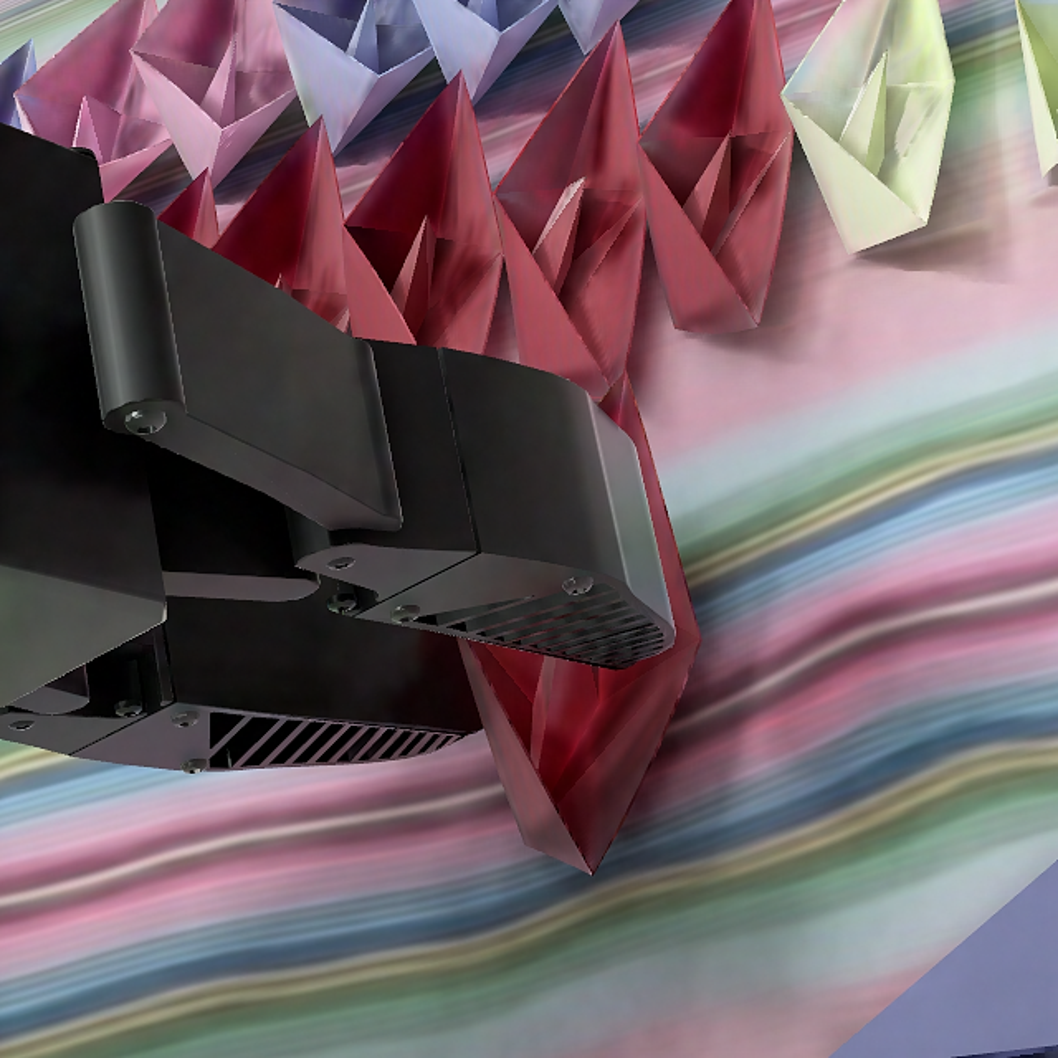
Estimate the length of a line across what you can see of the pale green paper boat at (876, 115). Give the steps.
Physical size ≈ 2.7 cm
Edges: (802, 144), (953, 87)
Apparent size = √((953 - 802)² + (144 - 87)²) = 161 px
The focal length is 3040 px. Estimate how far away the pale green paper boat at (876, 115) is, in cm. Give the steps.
Distance = focal length × physical size / apparent size = 3040 × 2.7 / 161 = 51.0 cm
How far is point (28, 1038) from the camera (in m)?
0.44
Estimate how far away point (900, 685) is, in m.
0.41
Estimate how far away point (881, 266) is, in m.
0.49
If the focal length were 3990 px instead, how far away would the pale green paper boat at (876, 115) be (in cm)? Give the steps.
Distance = focal length × physical size / apparent size = 3990 × 2.7 / 161 = 66.9 cm
